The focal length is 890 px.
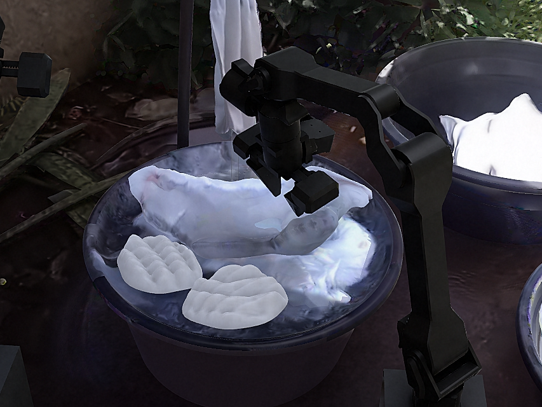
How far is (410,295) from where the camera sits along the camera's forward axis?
3.702ft

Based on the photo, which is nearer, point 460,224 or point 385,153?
point 385,153

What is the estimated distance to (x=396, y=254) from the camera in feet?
4.516

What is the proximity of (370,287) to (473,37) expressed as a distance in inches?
32.94

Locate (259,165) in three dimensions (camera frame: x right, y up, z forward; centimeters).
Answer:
(-1.7, 5.7, 134.3)

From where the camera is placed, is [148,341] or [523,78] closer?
[148,341]

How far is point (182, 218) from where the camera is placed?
1.428 m

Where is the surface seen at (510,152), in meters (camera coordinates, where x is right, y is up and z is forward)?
(0.482, 0.102, 1.788)

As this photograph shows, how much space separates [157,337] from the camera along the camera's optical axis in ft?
4.049

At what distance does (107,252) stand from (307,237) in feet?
1.034

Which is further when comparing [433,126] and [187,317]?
[187,317]

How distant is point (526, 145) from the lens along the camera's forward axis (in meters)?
1.798

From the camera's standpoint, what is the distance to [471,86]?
196.3cm

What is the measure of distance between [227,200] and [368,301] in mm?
313

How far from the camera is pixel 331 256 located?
1367 millimetres

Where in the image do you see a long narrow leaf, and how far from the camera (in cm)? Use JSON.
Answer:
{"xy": [106, 182], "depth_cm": 181.7}

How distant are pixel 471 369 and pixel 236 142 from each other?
47.8 centimetres

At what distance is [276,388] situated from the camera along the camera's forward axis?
1.361 m
